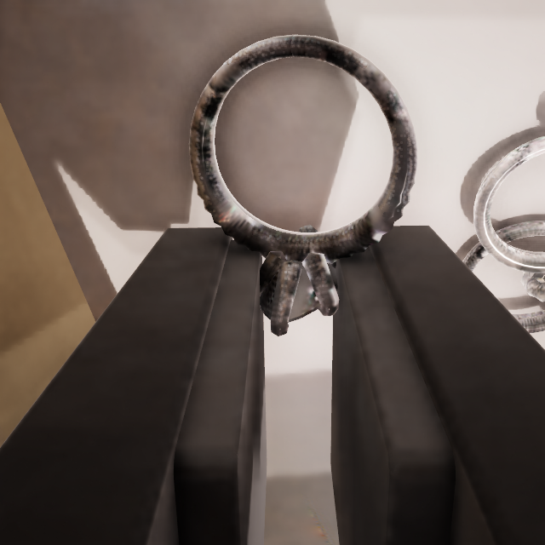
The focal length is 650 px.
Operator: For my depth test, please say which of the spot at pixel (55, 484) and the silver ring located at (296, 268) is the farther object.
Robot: The silver ring located at (296, 268) is the more distant one.
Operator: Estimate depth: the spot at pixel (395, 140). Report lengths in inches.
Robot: That's 2.0 inches.
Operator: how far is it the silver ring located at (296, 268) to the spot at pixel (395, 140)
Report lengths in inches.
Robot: Around 0.5 inches.
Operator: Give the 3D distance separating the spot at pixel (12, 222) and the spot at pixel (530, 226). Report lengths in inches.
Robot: ~2.4 inches
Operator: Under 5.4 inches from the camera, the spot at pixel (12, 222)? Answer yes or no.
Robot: yes
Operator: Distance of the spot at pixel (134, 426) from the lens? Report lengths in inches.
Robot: Looks like 1.2 inches.
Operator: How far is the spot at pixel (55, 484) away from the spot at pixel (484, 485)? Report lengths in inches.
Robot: They're about 0.7 inches apart.
